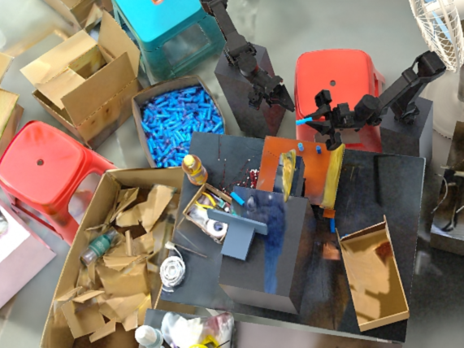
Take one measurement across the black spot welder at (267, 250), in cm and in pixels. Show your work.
Physical span ≈ 51.8 cm
Endpoints: (258, 307), (283, 153)
Span in the image = √((283 − 258)² + (307 − 153)²) = 156 px
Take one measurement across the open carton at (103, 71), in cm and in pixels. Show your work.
Physical span ≈ 44.0 cm
Endpoints: (51, 115), (136, 44)
Span in the image = √((136 − 51)² + (115 − 44)²) = 111 px
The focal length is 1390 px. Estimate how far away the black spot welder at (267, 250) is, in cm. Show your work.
Depth = focal length × physical span / span in the image = 1390 × 51.8 / 156 = 461.6 cm
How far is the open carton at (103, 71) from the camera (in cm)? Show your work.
Depth = focal length × physical span / span in the image = 1390 × 44.0 / 111 = 551.0 cm
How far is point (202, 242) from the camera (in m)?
4.635
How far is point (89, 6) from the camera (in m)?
5.471
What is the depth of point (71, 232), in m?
5.306
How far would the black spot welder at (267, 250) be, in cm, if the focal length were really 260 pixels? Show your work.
Depth = focal length × physical span / span in the image = 260 × 51.8 / 156 = 86.3 cm
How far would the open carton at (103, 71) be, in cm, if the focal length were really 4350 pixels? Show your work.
Depth = focal length × physical span / span in the image = 4350 × 44.0 / 111 = 1724.3 cm
